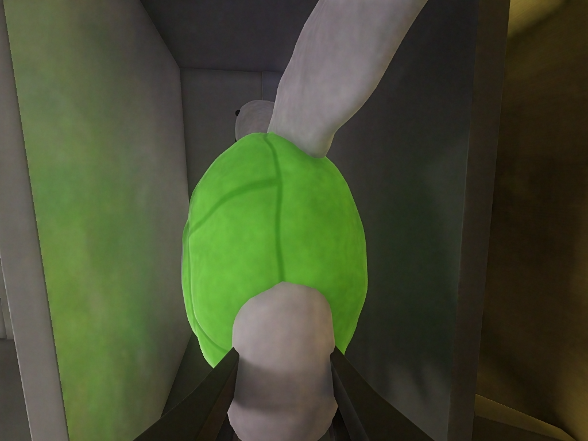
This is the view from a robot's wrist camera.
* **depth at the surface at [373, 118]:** 8.1 inches.
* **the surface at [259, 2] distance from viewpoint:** 9.3 inches.
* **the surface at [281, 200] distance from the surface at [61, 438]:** 5.9 inches.
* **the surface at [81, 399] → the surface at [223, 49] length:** 13.8 inches.
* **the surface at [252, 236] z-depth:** 3.9 inches.
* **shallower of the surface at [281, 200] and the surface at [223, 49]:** The surface at [281, 200].
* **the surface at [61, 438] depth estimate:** 4.8 inches.
